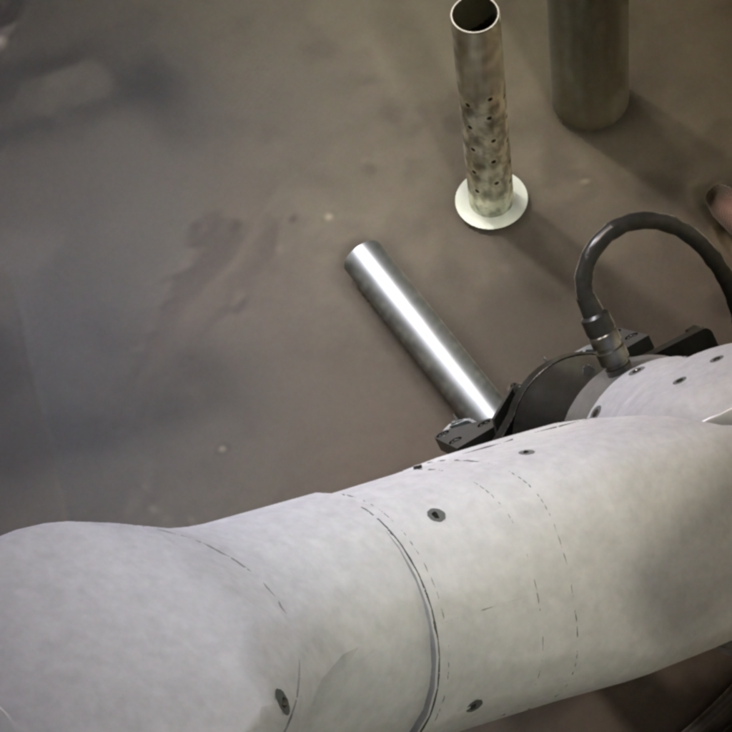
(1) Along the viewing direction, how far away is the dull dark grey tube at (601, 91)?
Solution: 119.3 cm
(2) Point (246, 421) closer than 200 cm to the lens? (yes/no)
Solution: yes
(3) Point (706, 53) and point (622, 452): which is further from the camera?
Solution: point (706, 53)
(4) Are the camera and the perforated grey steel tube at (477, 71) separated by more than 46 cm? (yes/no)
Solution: yes
